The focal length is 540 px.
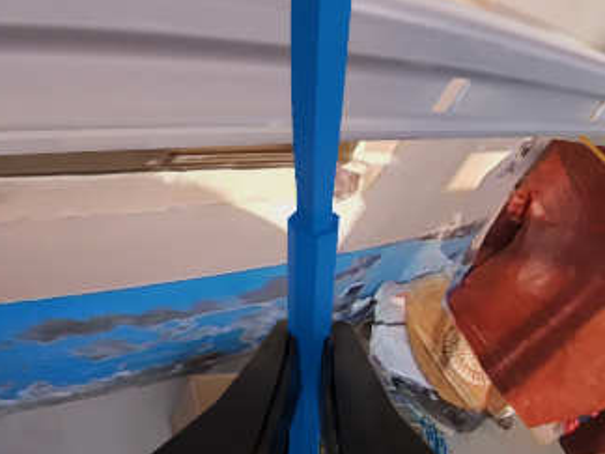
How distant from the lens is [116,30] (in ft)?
0.38

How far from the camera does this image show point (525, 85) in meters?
0.24

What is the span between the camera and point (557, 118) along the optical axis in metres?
0.30

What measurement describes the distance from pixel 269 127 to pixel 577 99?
0.22 metres

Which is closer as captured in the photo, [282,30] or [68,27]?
[68,27]

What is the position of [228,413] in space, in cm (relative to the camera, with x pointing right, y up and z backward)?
(-1.0, -2.4, -6.6)

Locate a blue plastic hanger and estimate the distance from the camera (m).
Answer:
(312, 79), 0.046 m

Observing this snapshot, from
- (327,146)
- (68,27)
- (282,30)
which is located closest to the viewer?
(327,146)

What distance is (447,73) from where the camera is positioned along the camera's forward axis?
7.82 inches

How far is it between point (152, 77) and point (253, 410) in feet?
0.31

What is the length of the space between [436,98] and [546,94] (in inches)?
3.78

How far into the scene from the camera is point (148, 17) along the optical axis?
10.7 cm

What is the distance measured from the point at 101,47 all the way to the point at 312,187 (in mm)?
79

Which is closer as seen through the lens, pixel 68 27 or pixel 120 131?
pixel 68 27

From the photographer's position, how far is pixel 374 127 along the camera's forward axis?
0.20 m

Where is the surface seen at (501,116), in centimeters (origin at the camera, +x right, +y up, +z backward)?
(10.0, 5.4, -25.3)

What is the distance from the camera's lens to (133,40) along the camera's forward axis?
0.12m

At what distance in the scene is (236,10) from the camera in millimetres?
117
